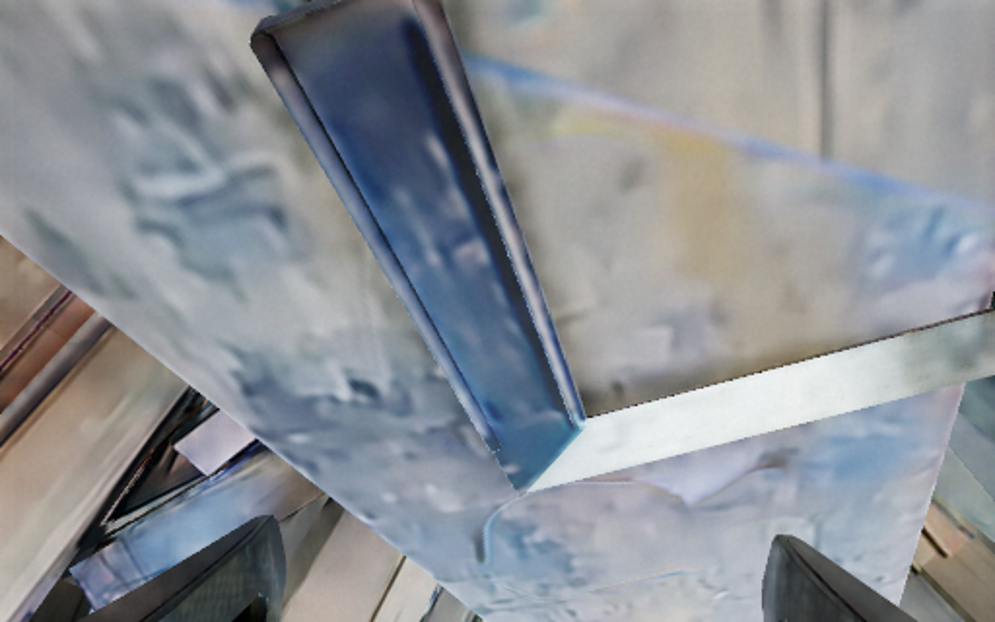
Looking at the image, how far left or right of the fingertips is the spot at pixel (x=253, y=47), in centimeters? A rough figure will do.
Just about 4 centimeters left.

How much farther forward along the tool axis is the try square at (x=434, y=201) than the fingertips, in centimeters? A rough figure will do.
Still 2 centimeters.

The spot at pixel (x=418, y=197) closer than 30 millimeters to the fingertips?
No

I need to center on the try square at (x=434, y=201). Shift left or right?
Hmm, left.

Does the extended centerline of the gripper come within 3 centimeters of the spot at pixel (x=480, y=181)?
No

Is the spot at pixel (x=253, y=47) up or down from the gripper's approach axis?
You'd move up.

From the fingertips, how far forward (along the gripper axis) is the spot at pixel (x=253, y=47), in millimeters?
9 millimeters forward.

